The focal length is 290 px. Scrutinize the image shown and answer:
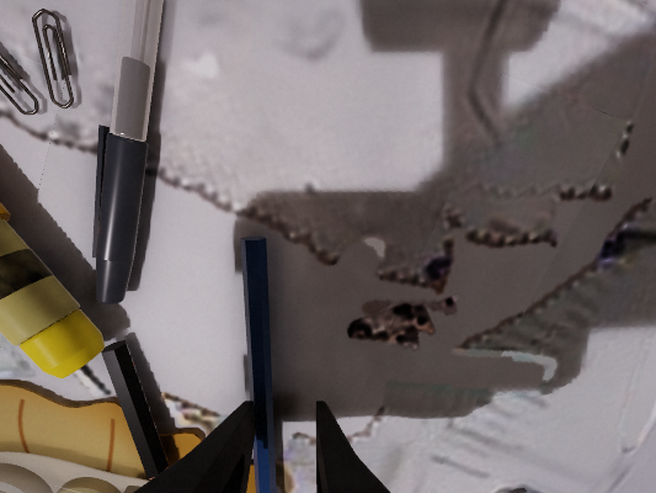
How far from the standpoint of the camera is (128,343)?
3.73 inches

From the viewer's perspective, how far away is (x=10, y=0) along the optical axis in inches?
2.72

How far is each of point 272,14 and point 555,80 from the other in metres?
0.082

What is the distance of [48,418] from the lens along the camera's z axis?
0.097 metres

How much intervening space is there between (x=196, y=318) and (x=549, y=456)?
0.150 meters

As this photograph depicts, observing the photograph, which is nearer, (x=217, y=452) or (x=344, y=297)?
(x=217, y=452)

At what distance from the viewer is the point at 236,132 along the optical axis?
0.082 m

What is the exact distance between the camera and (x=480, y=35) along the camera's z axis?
0.266ft

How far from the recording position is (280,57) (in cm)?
7.8

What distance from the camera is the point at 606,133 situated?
9.1cm

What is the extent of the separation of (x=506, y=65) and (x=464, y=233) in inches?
1.90

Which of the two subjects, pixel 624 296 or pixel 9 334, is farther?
pixel 624 296

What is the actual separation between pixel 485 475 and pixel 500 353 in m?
0.058

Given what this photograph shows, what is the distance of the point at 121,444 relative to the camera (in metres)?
0.102

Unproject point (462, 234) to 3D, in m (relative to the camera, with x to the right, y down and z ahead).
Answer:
(0.043, -0.004, 0.095)

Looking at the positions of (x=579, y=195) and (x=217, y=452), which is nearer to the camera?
(x=217, y=452)

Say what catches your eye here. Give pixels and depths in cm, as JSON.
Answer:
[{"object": "pen", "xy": [144, 61], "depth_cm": 6.9}, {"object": "yellow glue stick", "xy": [26, 313], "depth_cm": 7.2}, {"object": "blue pencil", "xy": [259, 319], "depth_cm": 8.8}, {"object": "short black pencil", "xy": [138, 409], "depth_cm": 9.2}]

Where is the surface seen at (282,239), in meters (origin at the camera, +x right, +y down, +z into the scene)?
(-0.015, -0.002, 0.091)
